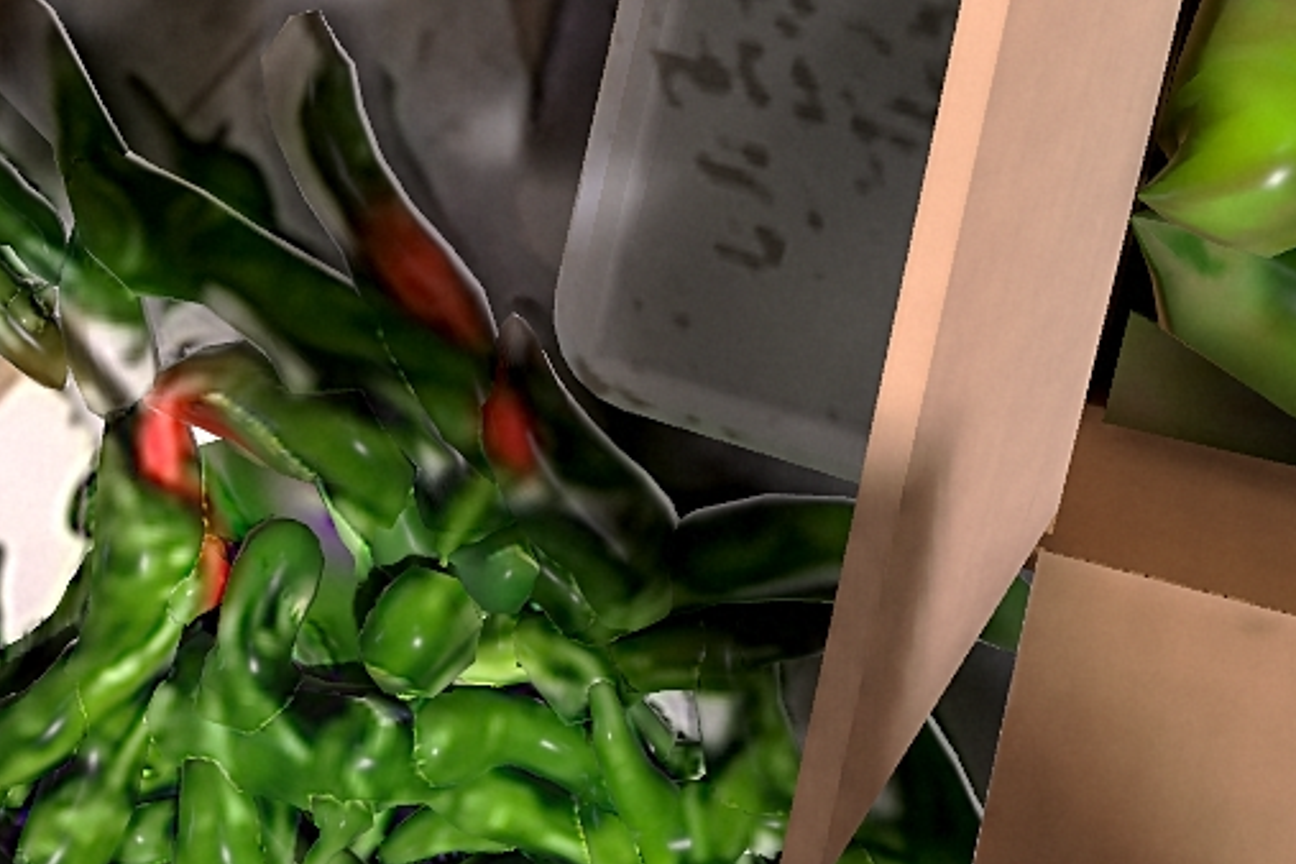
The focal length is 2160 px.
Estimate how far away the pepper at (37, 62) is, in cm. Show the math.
Actual span ≈ 2.4 cm
Edges: (0, 92), (68, 38)
Span in pixels = √((68 - 0)² + (92 - 38)²) = 87 px
Depth = focal length · actual span / span in pixels = 2160 · 2.4 / 87 = 59.6 cm
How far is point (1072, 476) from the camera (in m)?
0.252
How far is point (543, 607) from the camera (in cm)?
58.0
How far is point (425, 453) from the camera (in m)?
0.575
